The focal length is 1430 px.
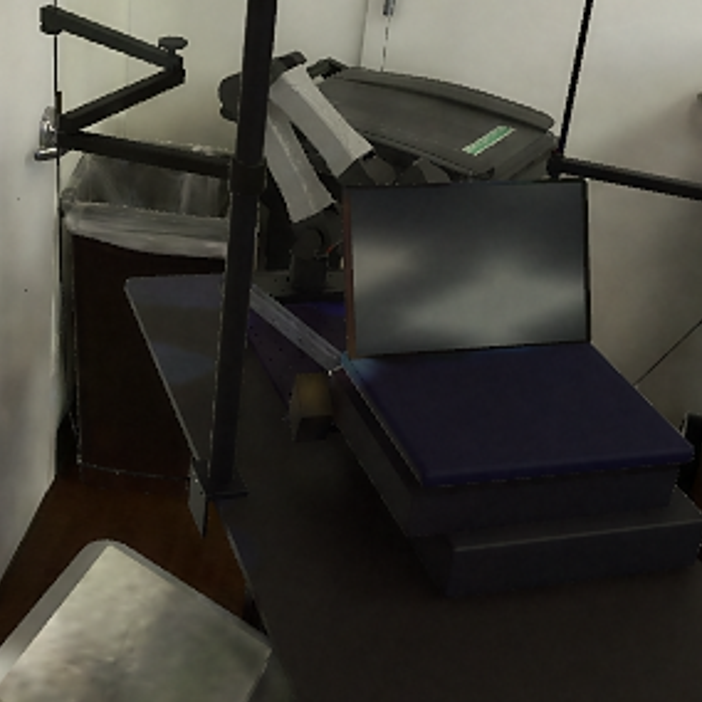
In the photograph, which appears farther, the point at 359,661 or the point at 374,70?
the point at 374,70

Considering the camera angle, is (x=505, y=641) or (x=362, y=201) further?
(x=362, y=201)

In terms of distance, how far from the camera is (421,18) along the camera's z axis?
3228 mm

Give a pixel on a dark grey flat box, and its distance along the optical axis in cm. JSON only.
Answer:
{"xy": [631, 537], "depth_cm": 184.6}

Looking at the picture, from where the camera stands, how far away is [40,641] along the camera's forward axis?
5.636 feet

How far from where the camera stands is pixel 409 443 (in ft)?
5.82

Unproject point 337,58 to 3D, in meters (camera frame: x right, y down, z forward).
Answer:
(-0.031, -0.681, 3.305)

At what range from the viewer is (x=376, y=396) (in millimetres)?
1862

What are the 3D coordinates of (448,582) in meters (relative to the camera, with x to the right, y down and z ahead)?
(0.118, 0.281, 1.775)

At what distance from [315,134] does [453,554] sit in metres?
0.79

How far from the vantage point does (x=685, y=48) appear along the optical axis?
320.1 centimetres

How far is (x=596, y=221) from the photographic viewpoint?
3.42m

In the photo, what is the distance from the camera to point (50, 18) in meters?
2.01

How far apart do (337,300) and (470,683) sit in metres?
0.89

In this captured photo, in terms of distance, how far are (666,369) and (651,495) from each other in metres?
1.78

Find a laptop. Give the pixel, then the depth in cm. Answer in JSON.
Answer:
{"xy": [495, 325], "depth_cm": 200.7}

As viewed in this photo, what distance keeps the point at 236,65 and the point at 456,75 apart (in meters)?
0.52

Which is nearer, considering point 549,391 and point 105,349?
point 549,391

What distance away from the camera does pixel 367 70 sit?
316.4 cm
